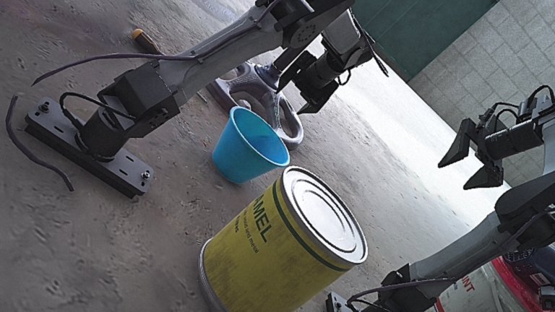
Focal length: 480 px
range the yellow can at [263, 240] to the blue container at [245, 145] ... 32.2 centimeters
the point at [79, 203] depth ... 66.3 centimeters
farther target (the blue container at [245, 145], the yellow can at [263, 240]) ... the blue container
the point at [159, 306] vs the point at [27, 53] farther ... the point at [27, 53]
